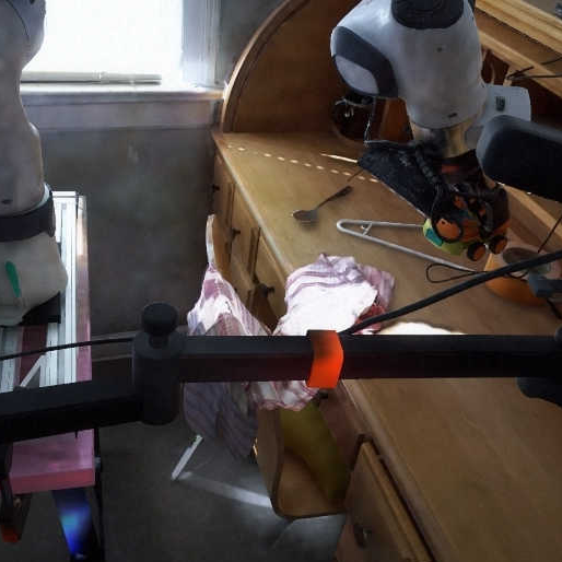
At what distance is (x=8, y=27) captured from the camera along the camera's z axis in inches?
25.70

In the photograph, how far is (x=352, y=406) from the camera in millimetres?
910

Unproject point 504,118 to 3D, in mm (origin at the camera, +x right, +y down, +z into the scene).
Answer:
(116, -84, 337)

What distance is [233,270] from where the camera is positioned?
57.19 inches

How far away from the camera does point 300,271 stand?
1060mm

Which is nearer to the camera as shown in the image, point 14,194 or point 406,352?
point 406,352

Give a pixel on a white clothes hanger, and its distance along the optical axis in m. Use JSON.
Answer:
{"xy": [431, 258], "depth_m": 1.147}

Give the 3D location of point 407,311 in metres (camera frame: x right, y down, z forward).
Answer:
(0.065, 0.016, 0.334)

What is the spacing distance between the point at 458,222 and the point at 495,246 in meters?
0.208

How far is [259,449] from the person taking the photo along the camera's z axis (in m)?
1.019

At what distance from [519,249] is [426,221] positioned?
313mm

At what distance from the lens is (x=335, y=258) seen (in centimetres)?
106.6

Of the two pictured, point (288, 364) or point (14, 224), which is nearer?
point (288, 364)

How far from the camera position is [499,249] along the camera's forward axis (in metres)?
0.890

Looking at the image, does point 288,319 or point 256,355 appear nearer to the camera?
point 256,355

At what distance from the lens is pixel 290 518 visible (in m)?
1.075

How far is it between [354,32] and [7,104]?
37.8 cm

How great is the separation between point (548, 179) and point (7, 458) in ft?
1.876
